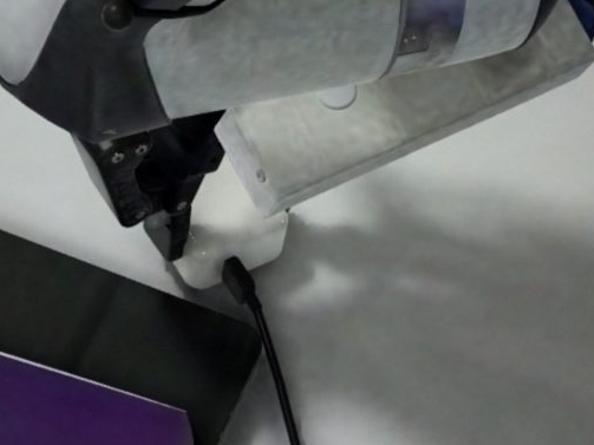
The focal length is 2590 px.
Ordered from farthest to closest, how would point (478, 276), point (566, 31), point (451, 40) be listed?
point (478, 276)
point (566, 31)
point (451, 40)

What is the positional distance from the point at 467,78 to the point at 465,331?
194 mm

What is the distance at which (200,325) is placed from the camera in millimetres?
1019

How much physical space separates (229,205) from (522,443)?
15.0 centimetres

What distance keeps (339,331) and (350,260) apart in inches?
1.39

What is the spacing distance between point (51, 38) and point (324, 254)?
36.7 centimetres

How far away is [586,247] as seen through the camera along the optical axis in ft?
3.536

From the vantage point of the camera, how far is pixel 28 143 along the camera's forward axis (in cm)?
108.1

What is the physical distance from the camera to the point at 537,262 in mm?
1071

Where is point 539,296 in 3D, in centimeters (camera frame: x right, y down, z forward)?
(9.9, 3.0, 106.1)

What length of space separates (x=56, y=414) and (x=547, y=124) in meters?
0.269

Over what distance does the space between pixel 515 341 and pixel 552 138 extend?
0.107 meters

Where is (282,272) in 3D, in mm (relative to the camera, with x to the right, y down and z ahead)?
(-6, 20, 1056)

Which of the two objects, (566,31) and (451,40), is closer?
(451,40)

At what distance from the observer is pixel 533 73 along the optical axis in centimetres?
88.6

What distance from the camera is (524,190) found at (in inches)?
43.00

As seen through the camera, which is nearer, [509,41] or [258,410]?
[509,41]

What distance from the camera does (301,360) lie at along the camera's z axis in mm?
1032

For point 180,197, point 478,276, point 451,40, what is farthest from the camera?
point 478,276

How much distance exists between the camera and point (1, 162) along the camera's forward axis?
107.4 centimetres

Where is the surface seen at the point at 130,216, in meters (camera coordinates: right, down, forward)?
(-0.063, -0.002, 0.983)

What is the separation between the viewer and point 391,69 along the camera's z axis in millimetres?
765

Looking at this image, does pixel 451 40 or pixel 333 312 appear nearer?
pixel 451 40
